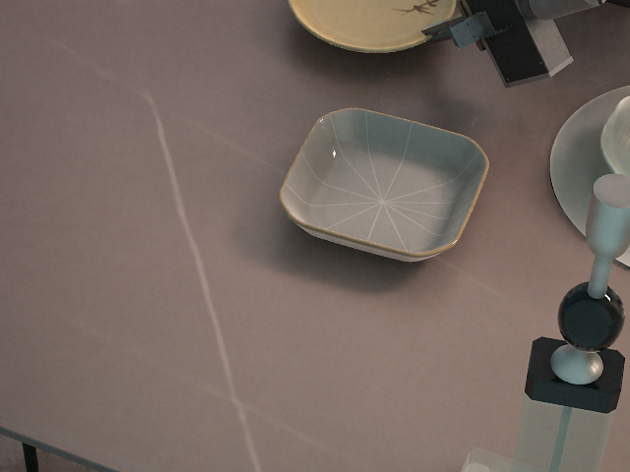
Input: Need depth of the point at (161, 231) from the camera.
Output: 2.01 m
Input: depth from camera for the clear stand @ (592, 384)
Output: 1.56 m
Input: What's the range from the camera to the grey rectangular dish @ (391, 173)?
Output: 2.08 m
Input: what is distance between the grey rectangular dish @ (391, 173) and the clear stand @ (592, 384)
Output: 0.58 m
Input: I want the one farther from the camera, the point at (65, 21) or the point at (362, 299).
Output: the point at (65, 21)
